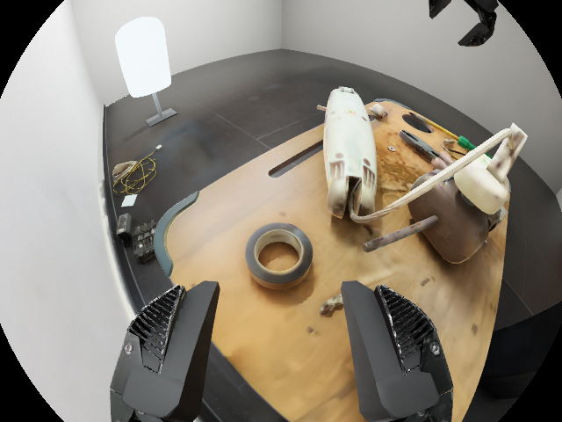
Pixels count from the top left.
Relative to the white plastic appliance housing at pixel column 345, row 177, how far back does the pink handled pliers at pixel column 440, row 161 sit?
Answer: 65 millimetres
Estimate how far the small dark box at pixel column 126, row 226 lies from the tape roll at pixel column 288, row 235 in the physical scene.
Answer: 868 millimetres
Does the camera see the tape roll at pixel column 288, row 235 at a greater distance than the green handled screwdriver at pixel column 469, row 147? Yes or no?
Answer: no
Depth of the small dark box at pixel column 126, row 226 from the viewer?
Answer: 724 millimetres
